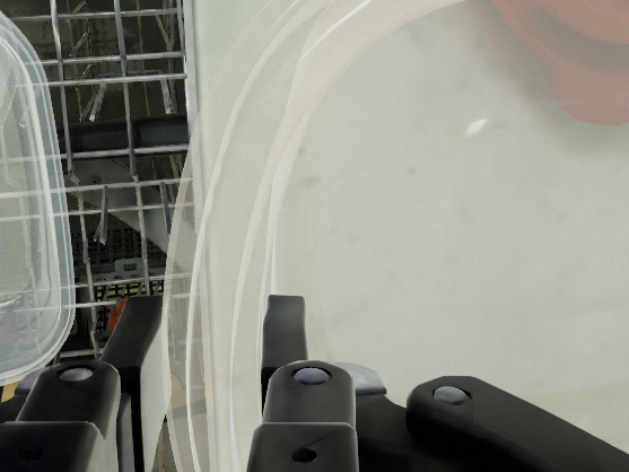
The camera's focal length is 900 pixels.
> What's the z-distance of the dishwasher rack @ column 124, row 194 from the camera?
668 mm.
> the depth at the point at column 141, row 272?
844 mm.
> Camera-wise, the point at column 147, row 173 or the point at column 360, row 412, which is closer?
The point at column 360, row 412.
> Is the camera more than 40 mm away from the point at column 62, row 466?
Yes.
